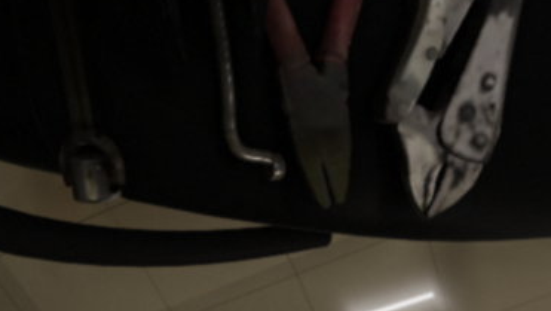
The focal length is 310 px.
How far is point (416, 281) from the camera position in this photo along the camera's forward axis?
116.2cm

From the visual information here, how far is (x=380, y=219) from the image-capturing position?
203 mm

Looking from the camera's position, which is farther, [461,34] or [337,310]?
[337,310]

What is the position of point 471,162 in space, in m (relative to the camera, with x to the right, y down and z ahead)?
(0.108, 0.005, 0.174)

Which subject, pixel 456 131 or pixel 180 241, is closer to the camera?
pixel 456 131

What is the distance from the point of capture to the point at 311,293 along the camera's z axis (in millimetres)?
1139

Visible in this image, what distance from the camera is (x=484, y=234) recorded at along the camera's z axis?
233 mm

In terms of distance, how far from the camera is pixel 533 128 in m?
0.204

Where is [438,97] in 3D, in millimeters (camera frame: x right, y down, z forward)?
(89, -31, 176)

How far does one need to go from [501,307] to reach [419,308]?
1.107 feet

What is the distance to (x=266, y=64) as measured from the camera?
0.557 feet

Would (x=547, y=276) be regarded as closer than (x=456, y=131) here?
No

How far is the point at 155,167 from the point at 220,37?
0.080 metres

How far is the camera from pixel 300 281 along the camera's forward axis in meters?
1.128

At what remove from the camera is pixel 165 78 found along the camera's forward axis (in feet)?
0.548

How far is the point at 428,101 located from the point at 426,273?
3.927ft

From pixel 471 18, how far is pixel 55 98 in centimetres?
22.5
